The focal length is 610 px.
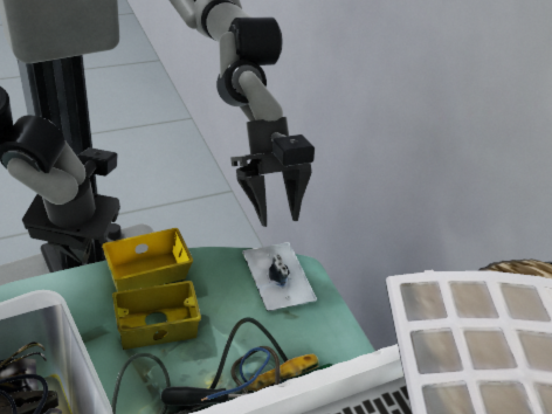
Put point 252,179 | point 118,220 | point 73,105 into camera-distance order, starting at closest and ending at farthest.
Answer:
1. point 252,179
2. point 73,105
3. point 118,220

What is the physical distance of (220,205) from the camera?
6.971ft

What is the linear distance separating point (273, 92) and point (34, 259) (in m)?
0.773

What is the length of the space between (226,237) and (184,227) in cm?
14.5

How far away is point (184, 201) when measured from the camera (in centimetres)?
211.6

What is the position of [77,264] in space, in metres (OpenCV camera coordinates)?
(-0.480, 0.140, 1.486)

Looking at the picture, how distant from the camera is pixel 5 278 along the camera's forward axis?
1545 millimetres

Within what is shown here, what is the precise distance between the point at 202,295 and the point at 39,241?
120.9cm

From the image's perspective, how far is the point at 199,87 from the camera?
2299 mm

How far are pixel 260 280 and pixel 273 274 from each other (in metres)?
0.022

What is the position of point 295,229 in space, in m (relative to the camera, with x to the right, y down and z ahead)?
(0.055, 0.065, 1.742)

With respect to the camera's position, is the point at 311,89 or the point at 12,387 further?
the point at 311,89

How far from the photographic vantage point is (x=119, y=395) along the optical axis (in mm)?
753

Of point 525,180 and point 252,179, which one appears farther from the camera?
point 525,180

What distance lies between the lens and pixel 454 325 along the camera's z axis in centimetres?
50.4

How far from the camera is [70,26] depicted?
3.103 ft

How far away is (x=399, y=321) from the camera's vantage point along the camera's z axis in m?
0.508
